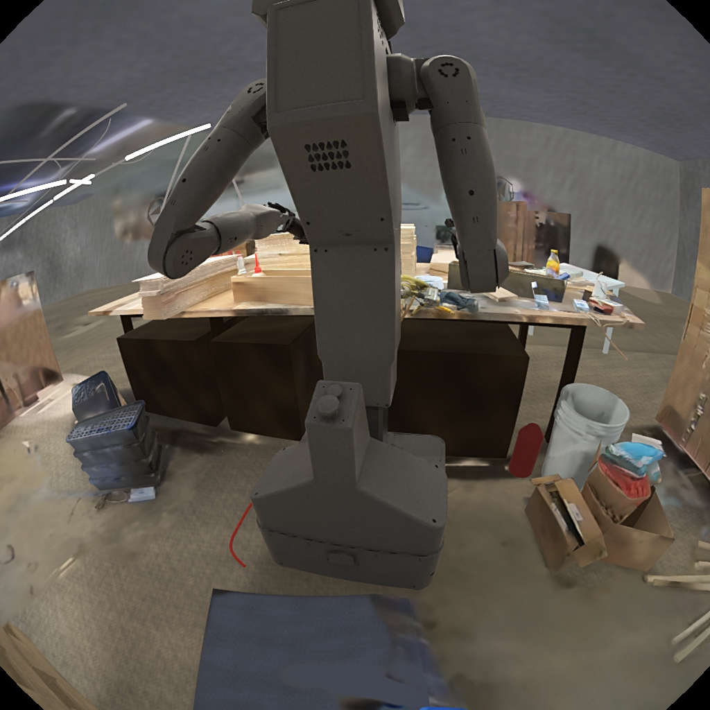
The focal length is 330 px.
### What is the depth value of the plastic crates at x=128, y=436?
Roughly 106.5 cm

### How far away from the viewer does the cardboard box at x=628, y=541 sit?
Roughly 63.9 cm

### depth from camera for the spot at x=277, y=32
Roughly 34.6 cm

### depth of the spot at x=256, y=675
Roughly 51.4 cm

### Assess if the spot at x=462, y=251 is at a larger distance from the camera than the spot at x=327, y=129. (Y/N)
Y

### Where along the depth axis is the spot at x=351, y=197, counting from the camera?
Roughly 53.9 cm

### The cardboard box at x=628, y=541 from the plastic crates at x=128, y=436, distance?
Roughly 183.9 cm

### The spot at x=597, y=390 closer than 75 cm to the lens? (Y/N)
N

